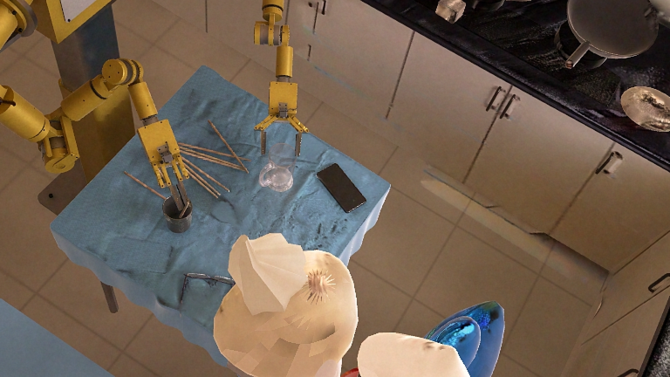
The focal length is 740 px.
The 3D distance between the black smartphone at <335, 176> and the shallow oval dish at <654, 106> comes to 1.12 m.
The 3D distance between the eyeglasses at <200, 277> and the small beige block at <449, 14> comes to 1.28 m.
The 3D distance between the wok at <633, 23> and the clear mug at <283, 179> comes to 1.41 m.
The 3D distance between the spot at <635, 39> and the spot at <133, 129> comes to 1.79 m.
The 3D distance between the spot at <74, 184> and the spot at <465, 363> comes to 1.72 m.
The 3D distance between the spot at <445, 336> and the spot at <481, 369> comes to 0.19 m.
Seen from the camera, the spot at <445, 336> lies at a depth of 2.11 m.
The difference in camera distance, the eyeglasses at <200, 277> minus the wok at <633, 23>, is -0.55 m.
